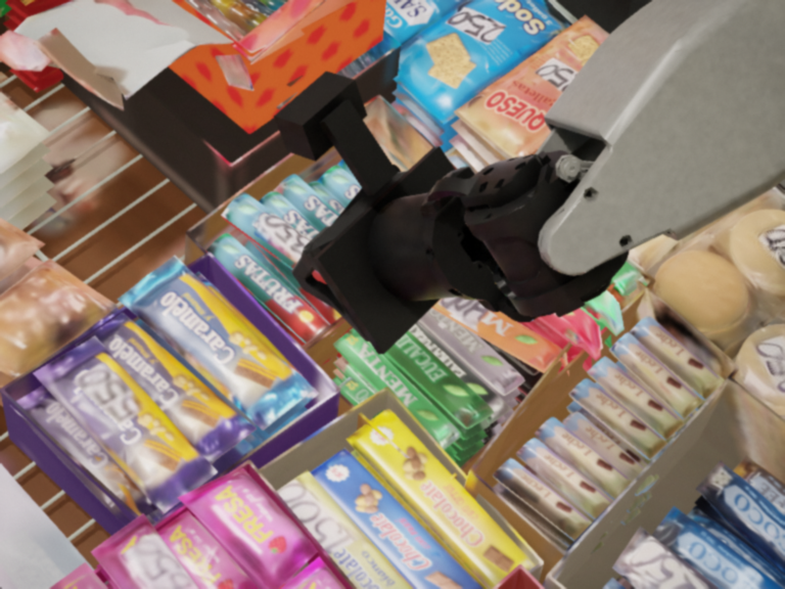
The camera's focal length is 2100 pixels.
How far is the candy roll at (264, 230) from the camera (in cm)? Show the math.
Physical size ≈ 2.1 cm
Opposite edges: (255, 243), (276, 215)
Size in pixels = √((276 − 255)² + (243 − 215)²) = 35 px
Distance = focal length × physical size ÷ size in pixels = 2100 × 2.1 ÷ 35 = 126.0 cm
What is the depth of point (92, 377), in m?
1.181
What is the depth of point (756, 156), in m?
1.019
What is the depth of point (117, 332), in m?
1.210
